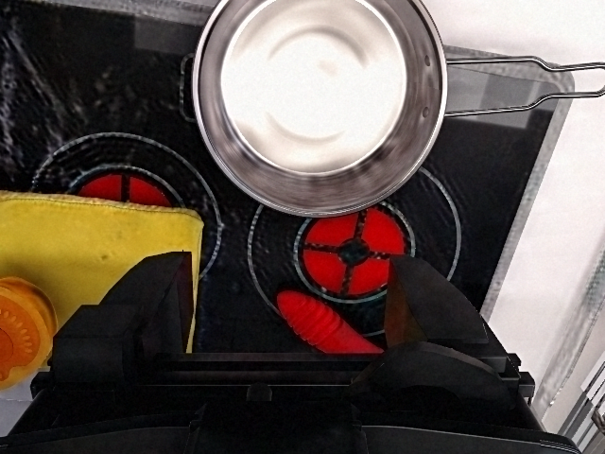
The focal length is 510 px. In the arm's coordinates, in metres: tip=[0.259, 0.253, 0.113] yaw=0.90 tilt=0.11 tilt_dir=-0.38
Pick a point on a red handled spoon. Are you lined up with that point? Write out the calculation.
Red handled spoon: at (319, 325)
Where the gripper would land: (286, 175)
Gap right in the image ≈ 0.015 m
Gap up in the image ≈ -0.079 m
Image right, in the arm's axes = (cos(yaw), sin(yaw)) = (cos(0.90), sin(0.90)) = (0.622, 0.783)
Image up, in the arm's axes = (-sin(yaw), cos(yaw)) = (-0.783, 0.622)
Move = gap right · image right + gap up · image up = 0.015 · (0.622, 0.783) + (-0.079) · (-0.783, 0.622) = (0.071, -0.037) m
Target = tip + move = (0.259, 0.253) + (0.071, -0.037) = (0.330, 0.216) m
Length of the move = √(0.071² + (-0.037)²) = 0.080 m
Lined up (within 0.02 m)? 0.080 ≥ 0.02, so no
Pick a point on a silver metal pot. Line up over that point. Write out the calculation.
Silver metal pot: at (340, 133)
Where the gripper would land: (286, 175)
Gap right in the image ≈ 0.024 m
Gap up in the image ≈ 0.018 m
Image right, in the arm's axes = (cos(yaw), sin(yaw)) = (cos(0.90), sin(0.90)) = (0.622, 0.783)
Image up, in the arm's axes = (-sin(yaw), cos(yaw)) = (-0.783, 0.622)
Move = gap right · image right + gap up · image up = 0.024 · (0.622, 0.783) + 0.018 · (-0.783, 0.622) = (0.001, 0.030) m
Target = tip + move = (0.259, 0.253) + (0.001, 0.030) = (0.260, 0.283) m
Length of the move = √(0.001² + 0.030²) = 0.030 m
Lined up before the move (within 0.02 m)? 0.030 ≥ 0.02, so no
